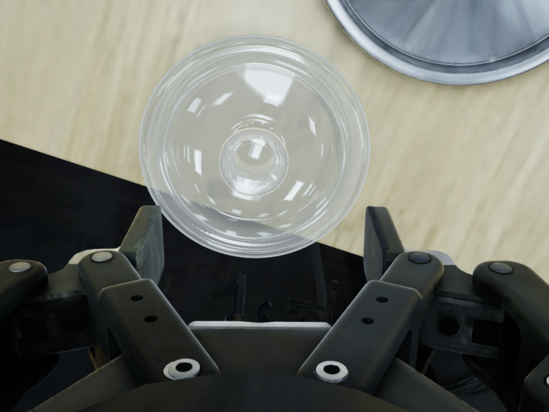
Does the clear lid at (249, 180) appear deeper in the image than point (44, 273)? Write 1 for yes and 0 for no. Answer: 1
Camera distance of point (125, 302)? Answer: about 12.7 centimetres
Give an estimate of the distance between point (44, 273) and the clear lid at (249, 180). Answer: about 9.9 centimetres
